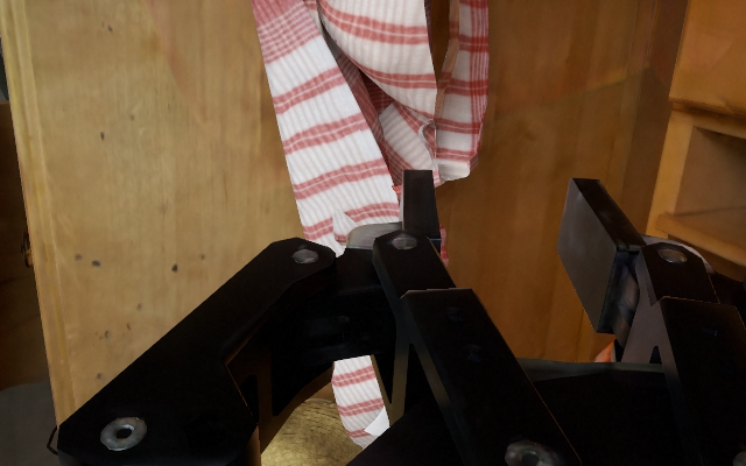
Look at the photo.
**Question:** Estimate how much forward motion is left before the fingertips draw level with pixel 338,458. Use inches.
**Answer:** ~9.1 in

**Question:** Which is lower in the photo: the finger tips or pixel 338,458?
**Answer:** Pixel 338,458

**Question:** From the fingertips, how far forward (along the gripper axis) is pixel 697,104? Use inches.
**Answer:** ~7.9 in

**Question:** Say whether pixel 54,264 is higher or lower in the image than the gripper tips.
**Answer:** Lower

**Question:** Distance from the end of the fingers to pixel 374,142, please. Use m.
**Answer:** ~0.218 m

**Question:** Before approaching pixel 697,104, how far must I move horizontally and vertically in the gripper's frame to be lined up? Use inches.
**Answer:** 5.6 in to the right / 1.3 in down

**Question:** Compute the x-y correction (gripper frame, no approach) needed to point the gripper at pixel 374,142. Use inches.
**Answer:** 1.4 in to the left / 2.3 in down

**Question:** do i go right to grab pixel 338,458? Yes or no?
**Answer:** No

